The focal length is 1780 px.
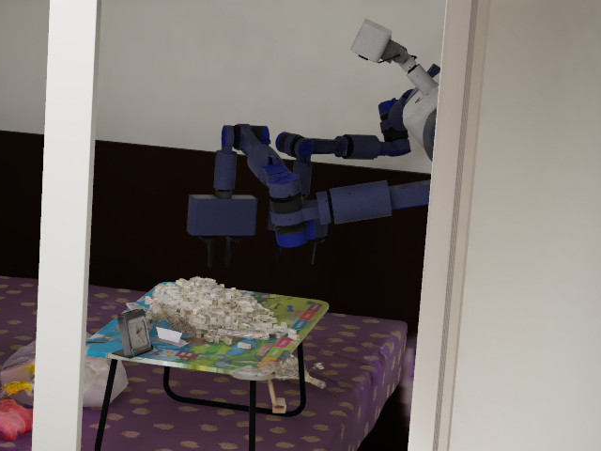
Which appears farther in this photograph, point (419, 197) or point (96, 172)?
point (96, 172)

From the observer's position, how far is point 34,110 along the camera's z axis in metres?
5.205

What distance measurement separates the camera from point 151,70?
5.119m

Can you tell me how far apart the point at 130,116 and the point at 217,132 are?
0.851ft

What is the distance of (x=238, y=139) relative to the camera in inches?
153.27

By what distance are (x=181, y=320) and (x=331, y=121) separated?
1.402 metres

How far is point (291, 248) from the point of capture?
5133mm

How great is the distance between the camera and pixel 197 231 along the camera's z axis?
12.847 feet

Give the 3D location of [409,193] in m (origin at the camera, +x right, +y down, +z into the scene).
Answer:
(0.222, -0.066, 3.608)

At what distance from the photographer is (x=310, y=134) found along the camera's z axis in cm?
507.6

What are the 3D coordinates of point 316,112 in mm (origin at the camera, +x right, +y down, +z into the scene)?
(47, -322, 5059)

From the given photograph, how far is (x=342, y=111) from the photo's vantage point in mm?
5046

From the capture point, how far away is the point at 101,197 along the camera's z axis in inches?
204.81

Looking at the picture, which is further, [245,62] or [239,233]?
[245,62]

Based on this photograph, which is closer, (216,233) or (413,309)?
(216,233)

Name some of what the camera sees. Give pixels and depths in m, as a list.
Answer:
- black alarm clock (129,322): 3.620 m
- white folded paper (169,334): 3.719 m

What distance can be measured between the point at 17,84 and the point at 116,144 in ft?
1.136

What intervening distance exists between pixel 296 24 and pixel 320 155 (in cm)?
37.8
